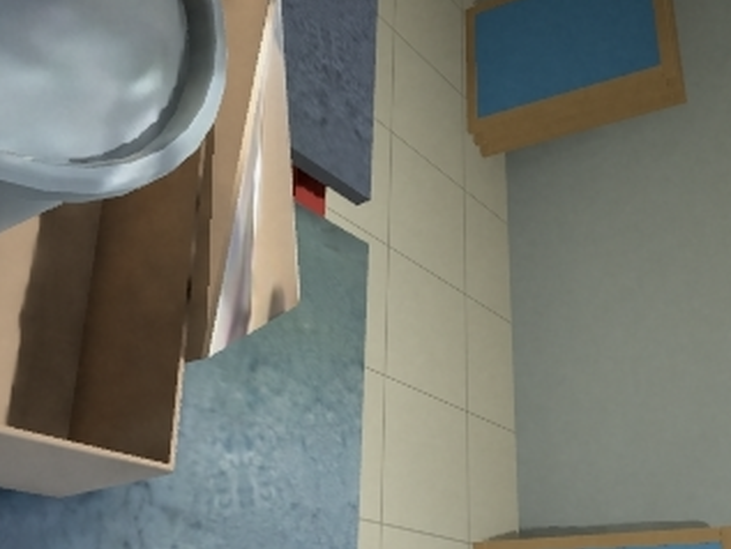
So how far away from us is the spot at pixel <337, 31> in this picture? (Unit: centimeters)
84 centimetres
So how far away from us is the spot at pixel <91, 485> in this picture? (Unit: centimeters)
44 centimetres
So how far away from us is the spot at pixel <12, 54> in this picture? (Unit: centimeters)
30 centimetres
So how far away from us is the spot at pixel <79, 192> in this picture? (Unit: centimeters)
29 centimetres
So how far away from us is the spot at pixel <134, 351> in this picture? (Unit: centimeters)
47 centimetres
So how far away from us is the spot at pixel <210, 8> in this picture? (Unit: centimeters)
37 centimetres
how far away is the spot at pixel <266, 515> from the camera in this shot
(Unit: centimeters)
59 centimetres
